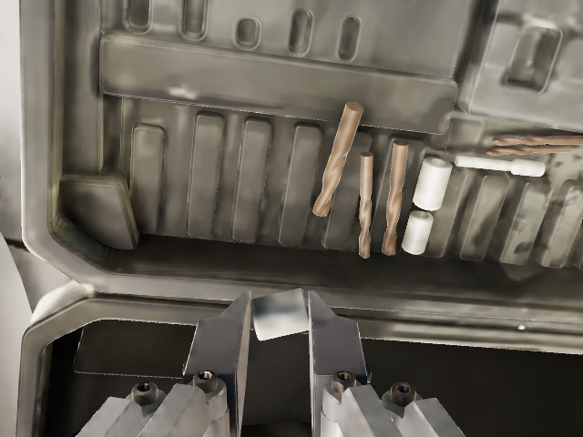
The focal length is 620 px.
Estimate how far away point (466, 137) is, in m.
0.248
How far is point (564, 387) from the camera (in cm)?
31.6
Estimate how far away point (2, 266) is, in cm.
48.1
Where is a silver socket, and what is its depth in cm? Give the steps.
Position in the image: (293, 310)
Opposite edges: (253, 320), (306, 308)
Apparent size = √((306 − 253)² + (320 − 308)²) = 54 px
Physical size ≈ 1.7 cm
Depth = focal length × physical size / apparent size = 620 × 1.7 / 54 = 19.5 cm
